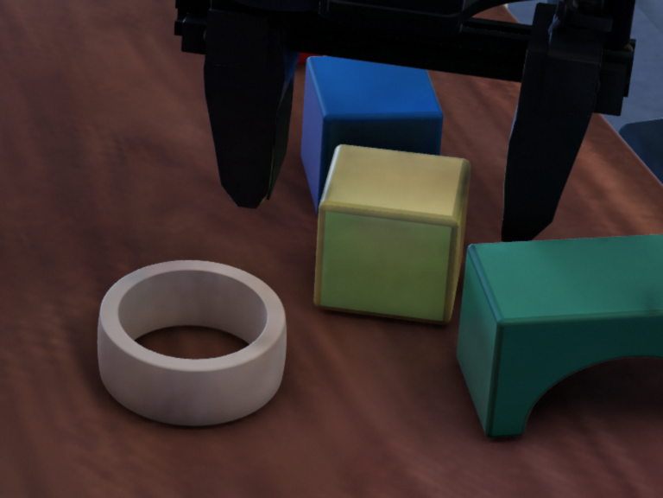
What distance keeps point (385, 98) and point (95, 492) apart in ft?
0.436

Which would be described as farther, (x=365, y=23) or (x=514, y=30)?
(x=514, y=30)

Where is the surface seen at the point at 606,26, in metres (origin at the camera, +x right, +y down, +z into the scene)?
(0.058, -0.047, 0.520)

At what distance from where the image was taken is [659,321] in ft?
1.682

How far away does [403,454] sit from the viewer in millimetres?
518

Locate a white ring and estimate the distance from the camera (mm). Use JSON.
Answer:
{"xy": [165, 286], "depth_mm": 544}

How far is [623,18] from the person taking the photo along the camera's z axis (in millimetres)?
523

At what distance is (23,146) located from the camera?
61.4 centimetres

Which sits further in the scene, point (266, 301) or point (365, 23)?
point (266, 301)

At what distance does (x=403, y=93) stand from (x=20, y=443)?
5.28 inches

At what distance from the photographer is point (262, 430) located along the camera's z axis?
52.2 centimetres

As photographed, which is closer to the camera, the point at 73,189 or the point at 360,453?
the point at 360,453

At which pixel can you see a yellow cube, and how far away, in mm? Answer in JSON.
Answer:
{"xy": [401, 239], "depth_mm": 545}

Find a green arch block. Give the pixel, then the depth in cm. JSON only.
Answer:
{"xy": [585, 282], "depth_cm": 51.9}

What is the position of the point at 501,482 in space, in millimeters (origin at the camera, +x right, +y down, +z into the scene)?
(35, 48, 512)

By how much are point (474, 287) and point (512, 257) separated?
0.010 metres

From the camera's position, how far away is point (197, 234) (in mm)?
584

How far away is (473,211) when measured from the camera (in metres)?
0.600

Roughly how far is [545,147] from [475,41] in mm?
27

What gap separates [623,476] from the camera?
1.691 ft
